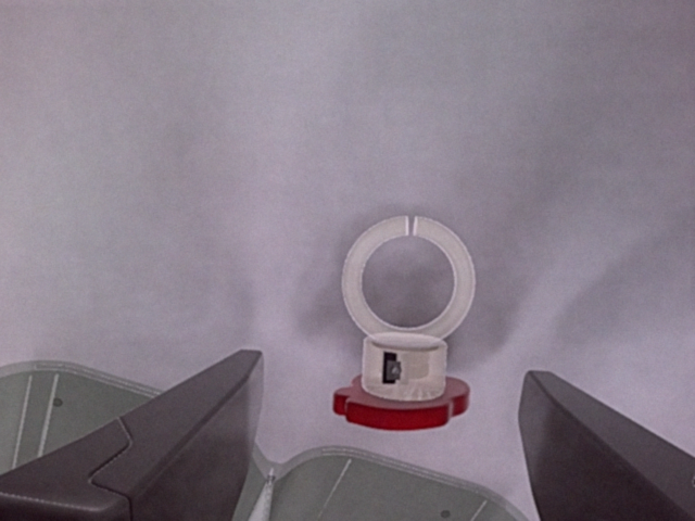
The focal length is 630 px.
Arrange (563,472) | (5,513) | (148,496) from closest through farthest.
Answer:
(5,513) < (148,496) < (563,472)

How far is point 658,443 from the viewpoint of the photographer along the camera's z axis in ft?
0.26

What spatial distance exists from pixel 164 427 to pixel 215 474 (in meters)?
0.01

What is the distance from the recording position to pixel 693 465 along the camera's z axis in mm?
75

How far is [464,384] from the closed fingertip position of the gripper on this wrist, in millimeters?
14

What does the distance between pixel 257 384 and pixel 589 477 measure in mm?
53

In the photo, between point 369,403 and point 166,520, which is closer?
point 166,520

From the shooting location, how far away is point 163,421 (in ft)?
0.25

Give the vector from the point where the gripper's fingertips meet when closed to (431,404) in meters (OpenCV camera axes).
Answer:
(0.006, 0.000, -0.011)

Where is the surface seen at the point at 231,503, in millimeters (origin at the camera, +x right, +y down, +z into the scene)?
(-17, 37, 94)

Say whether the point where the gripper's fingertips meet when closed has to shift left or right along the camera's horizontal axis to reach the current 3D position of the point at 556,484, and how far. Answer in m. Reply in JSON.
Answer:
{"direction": "right", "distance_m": 0.023}

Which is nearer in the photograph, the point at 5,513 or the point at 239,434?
the point at 5,513

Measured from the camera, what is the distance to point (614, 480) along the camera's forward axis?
7.6 cm

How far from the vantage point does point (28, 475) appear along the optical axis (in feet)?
0.20

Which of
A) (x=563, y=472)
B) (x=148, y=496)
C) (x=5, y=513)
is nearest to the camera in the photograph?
(x=5, y=513)

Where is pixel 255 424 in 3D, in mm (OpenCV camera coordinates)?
(-16, 28, 106)

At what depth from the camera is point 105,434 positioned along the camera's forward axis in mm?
73

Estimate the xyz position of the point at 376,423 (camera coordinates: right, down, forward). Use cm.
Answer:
(0.5, 2.6, 9.8)

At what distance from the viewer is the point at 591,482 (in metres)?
0.08

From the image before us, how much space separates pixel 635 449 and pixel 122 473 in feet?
0.20

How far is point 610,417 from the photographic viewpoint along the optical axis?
88mm

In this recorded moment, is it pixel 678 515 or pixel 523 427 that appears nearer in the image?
pixel 678 515

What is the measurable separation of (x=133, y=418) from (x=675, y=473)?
65 mm

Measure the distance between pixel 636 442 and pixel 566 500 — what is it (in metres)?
0.01

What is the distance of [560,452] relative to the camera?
9.1cm
